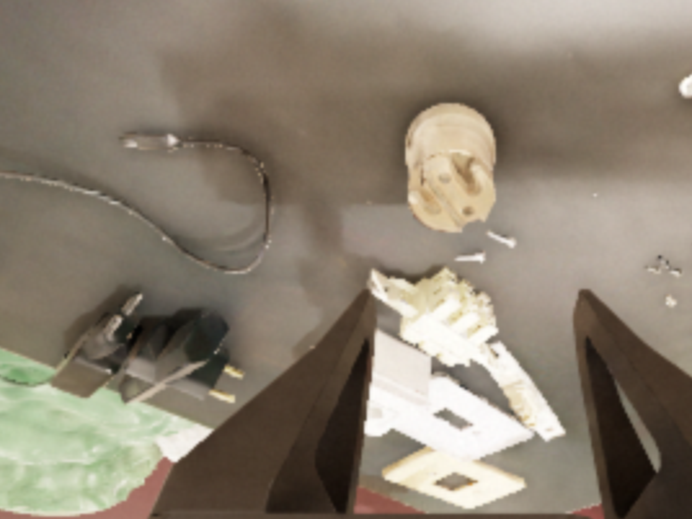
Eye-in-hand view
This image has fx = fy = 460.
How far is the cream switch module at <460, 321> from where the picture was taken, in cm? 24.6 centimetres
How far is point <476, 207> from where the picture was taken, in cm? 17.6 centimetres
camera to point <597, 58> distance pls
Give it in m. 0.169 metres
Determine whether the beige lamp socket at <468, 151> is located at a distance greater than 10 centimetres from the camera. Yep
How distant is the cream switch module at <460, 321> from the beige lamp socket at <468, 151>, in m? 0.108 metres
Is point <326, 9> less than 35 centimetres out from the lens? Yep
